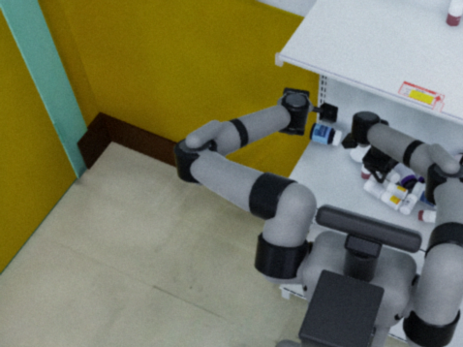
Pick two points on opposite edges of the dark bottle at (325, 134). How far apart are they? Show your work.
Actual size ≈ 6.8 cm
Endpoints: (311, 130), (333, 137)
Apparent size = sqrt((333 - 311)^2 + (137 - 130)^2) = 23 px
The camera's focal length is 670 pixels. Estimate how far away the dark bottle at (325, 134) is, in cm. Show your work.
Depth = focal length * actual size / apparent size = 670 * 6.8 / 23 = 198.1 cm
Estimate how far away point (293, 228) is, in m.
1.20
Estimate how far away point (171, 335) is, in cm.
234.5
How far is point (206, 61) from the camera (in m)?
2.11
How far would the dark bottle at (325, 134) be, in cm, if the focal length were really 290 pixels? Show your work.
Depth = focal length * actual size / apparent size = 290 * 6.8 / 23 = 85.7 cm
